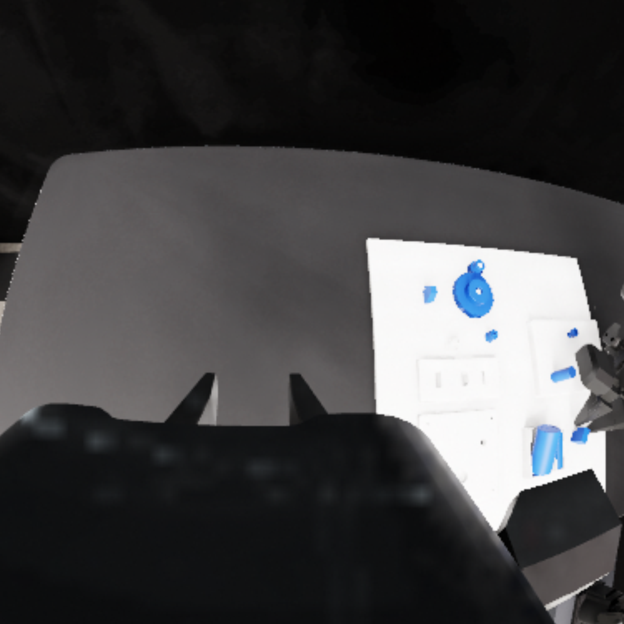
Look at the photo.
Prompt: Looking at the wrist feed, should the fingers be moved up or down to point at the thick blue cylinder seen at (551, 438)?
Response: Down.

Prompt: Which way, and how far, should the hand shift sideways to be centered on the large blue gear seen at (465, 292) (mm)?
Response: 260 millimetres right.

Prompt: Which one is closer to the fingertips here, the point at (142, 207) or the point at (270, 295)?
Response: The point at (270, 295).

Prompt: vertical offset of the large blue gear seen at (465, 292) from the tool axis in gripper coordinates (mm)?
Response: 117 millimetres down.

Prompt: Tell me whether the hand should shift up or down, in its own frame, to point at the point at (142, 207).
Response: Down.

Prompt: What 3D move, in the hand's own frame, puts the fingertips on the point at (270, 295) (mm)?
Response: 9 millimetres right / 127 millimetres down / 284 millimetres forward.

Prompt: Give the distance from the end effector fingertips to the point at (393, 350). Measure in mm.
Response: 321 millimetres.

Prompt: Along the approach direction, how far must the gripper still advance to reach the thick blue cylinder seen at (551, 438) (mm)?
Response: 97 millimetres.

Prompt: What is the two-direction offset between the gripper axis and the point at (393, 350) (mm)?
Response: 154 millimetres right / 168 millimetres down.

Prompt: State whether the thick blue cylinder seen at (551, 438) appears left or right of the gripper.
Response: Right.

